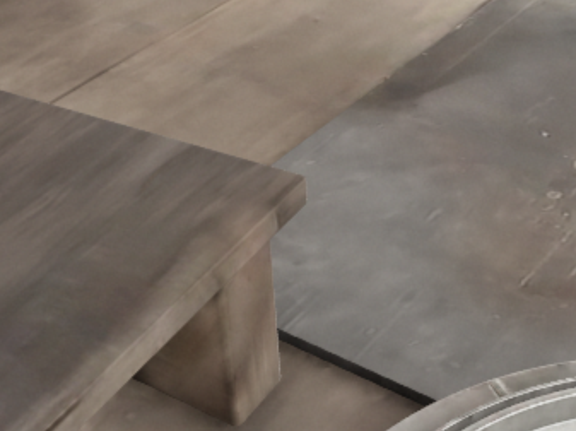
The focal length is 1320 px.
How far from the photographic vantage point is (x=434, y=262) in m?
0.60

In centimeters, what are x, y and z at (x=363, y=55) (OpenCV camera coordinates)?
(4.4, -9.4, 77.9)

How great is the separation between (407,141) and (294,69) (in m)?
0.11

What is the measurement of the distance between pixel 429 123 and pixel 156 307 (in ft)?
0.94

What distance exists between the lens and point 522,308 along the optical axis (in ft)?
1.86

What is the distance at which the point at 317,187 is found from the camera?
65.4cm

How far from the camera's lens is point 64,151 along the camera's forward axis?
0.54m

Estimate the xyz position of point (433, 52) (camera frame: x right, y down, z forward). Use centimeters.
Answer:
(8.4, -9.4, 76.3)

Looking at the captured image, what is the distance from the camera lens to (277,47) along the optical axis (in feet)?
2.60

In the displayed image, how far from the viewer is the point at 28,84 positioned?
2.528 feet

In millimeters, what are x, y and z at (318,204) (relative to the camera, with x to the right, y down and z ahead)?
(15, -5, 641)

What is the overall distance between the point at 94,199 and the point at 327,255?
0.14 meters

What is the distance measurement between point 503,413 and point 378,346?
8.91 inches

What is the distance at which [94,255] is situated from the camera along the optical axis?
1.563 ft

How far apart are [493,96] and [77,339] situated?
35.0 cm

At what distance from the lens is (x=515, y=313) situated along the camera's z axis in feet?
1.85

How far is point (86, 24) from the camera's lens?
0.83 meters
